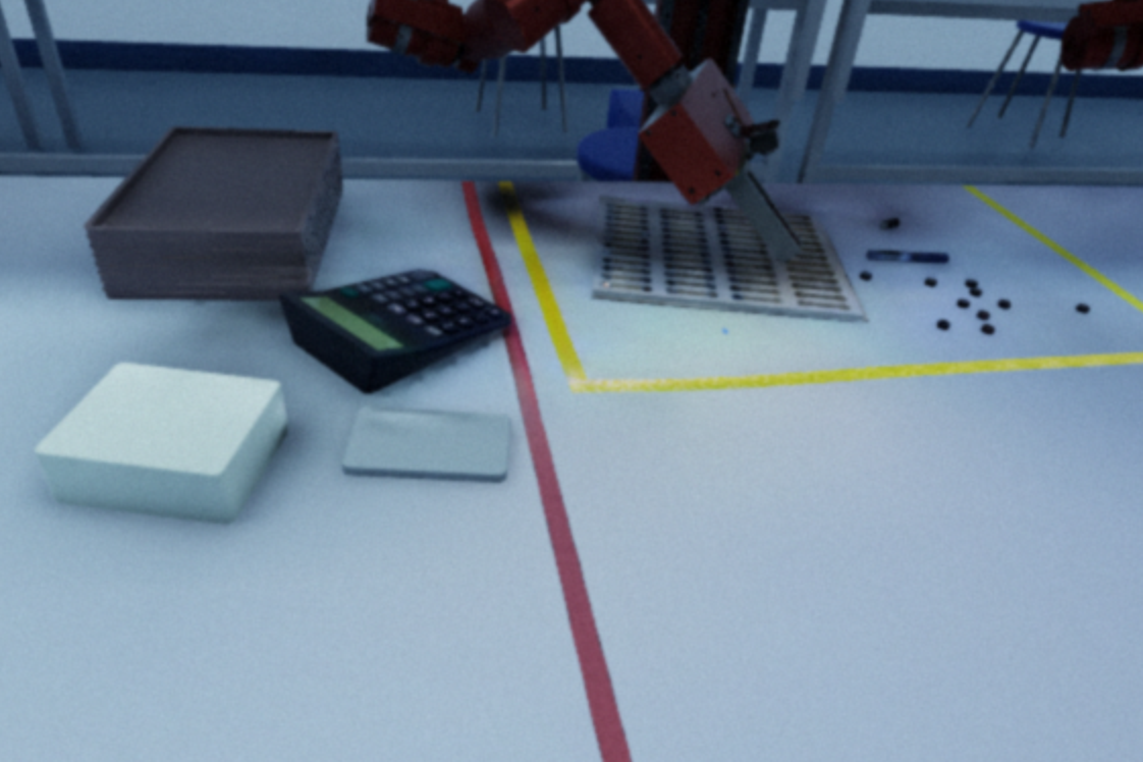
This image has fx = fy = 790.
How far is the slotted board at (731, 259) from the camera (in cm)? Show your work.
Physical span ~ 24.2 cm
Endpoints: (595, 247), (845, 270)
Apparent span = sqrt((845 - 595)**2 + (270 - 247)**2) = 251 px
Distance = focal length * physical span / apparent span = 790 * 24.2 / 251 = 76.2 cm
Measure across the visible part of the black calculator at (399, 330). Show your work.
Physical span ~ 16.4 cm
Endpoints: (299, 347), (508, 312)
Apparent span = sqrt((508 - 299)**2 + (347 - 312)**2) = 212 px
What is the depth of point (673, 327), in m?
0.672
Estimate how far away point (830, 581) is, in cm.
45.8
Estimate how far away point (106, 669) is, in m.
0.384
